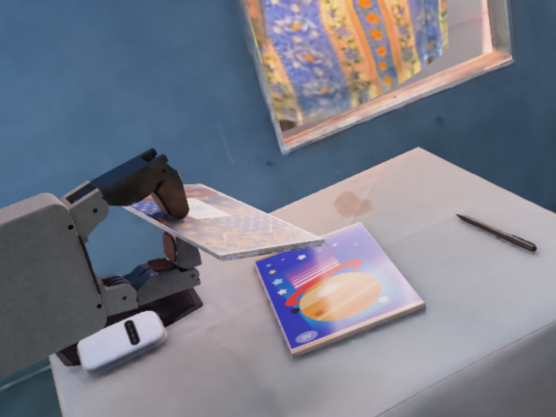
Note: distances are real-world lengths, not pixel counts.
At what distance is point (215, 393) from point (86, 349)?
0.665 ft

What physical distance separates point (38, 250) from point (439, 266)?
47.0 centimetres

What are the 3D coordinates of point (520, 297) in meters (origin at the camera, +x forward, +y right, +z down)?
(0.760, 0.272, 0.100)

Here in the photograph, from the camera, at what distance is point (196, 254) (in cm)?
77.8

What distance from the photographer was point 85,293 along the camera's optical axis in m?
0.714

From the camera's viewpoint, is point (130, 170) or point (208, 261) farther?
point (208, 261)

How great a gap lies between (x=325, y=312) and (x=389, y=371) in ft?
0.425

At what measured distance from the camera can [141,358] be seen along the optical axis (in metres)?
0.853

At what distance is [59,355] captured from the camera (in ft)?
2.960

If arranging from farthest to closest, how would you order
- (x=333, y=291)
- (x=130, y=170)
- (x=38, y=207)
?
(x=333, y=291) > (x=130, y=170) > (x=38, y=207)

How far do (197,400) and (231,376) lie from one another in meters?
0.045

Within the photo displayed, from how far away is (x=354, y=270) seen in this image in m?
0.881

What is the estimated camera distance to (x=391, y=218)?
0.985m

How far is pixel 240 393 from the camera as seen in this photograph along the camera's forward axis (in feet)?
2.456

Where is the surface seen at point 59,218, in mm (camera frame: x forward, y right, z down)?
(674, -211, 10)

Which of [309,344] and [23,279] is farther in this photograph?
[309,344]

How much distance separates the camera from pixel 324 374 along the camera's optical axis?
0.739 m
